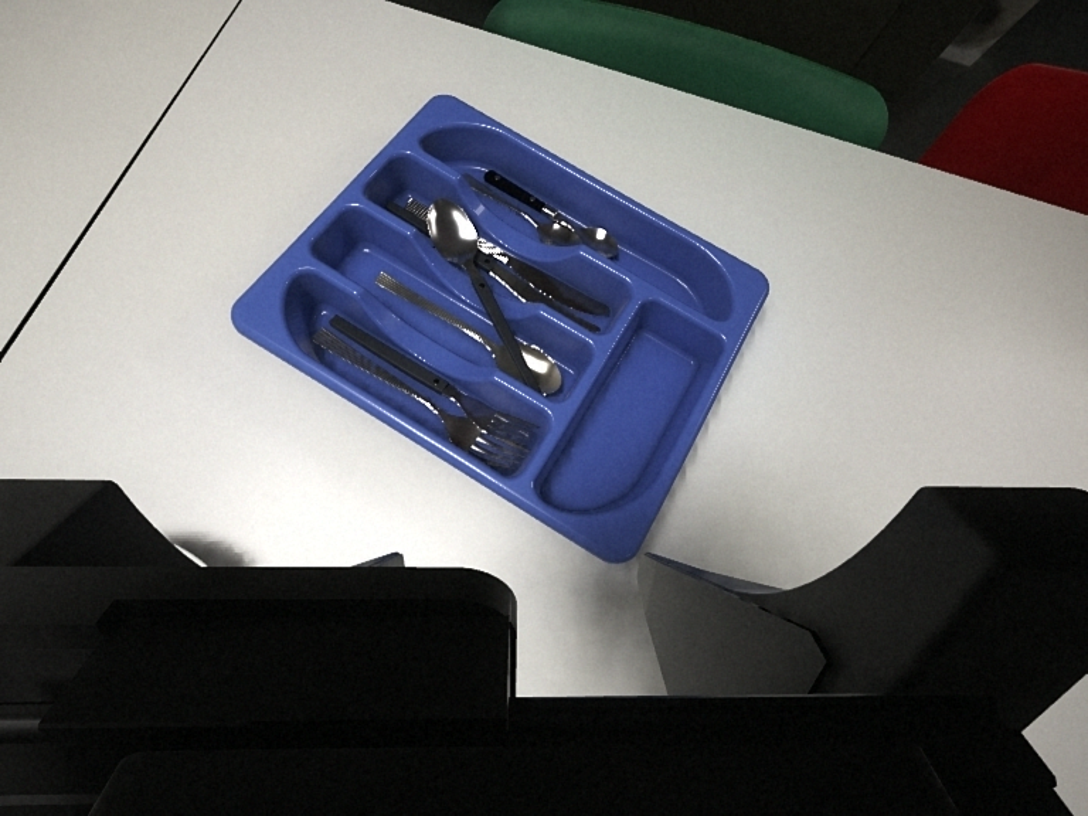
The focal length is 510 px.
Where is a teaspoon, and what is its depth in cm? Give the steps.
Pixel: (590, 238)
Opposite edges: (486, 172), (617, 251)
Span in the image = √((617 - 486)² + (251 - 172)²) = 153 px
Actual span ≈ 14.6 cm
Depth = focal length · actual span / span in the image = 510 · 14.6 / 153 = 48.7 cm
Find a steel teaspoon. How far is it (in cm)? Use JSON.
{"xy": [546, 231], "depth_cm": 47.5}
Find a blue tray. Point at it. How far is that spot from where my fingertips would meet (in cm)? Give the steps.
Where the fingertips would meet: pixel (523, 563), depth ≈ 15.9 cm
Blue tray: pixel (656, 401), depth ≈ 43.9 cm
Forward = object depth - fingertip depth = 43.9 - 15.9 = 28.0 cm
Right of the fingertips ≈ 10.4 cm
Down from the fingertips ≈ -5.4 cm
Total distance = √(forward² + right² + down²) = √(28.0² + 10.4² + (-5.4)²) = 30.4 cm
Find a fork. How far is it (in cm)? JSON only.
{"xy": [466, 429], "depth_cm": 40.8}
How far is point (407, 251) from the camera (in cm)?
42.8
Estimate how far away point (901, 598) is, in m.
0.06
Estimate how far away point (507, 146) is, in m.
0.46
